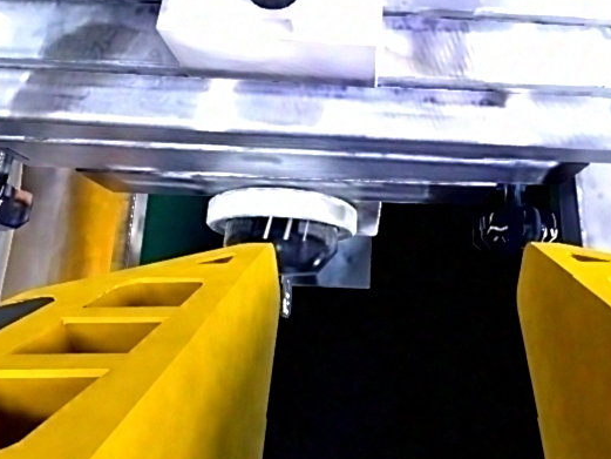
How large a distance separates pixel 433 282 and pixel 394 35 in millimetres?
951

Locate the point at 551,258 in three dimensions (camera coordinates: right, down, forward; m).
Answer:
(0.037, 0.004, 0.066)

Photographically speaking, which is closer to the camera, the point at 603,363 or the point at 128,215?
the point at 603,363

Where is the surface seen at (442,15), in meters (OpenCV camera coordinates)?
(0.062, -0.096, 0.197)

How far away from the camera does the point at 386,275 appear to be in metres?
1.100

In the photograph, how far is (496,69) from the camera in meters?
0.184

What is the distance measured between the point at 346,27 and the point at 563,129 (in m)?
0.097

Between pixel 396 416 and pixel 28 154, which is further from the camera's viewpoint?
pixel 396 416

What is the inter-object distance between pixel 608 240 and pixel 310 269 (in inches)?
10.83

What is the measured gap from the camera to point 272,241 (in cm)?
25.2

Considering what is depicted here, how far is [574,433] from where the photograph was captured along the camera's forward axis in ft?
0.192

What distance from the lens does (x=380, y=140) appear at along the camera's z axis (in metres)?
0.185

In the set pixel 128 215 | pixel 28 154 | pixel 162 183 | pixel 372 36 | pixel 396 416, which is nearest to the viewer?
pixel 372 36

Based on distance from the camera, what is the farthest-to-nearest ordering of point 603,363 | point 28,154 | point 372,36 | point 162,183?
point 162,183 > point 28,154 > point 372,36 > point 603,363

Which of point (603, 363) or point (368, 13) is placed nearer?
point (603, 363)

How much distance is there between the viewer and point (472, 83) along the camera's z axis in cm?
18.7

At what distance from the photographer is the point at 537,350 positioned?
73 millimetres

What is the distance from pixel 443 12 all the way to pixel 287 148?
92 mm

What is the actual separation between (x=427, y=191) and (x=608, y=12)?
11.8 centimetres

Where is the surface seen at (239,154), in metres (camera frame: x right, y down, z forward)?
(-0.028, -0.034, 0.215)

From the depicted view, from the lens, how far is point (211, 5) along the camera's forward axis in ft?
0.557

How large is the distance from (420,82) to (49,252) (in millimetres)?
361

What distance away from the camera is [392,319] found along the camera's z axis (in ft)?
3.533
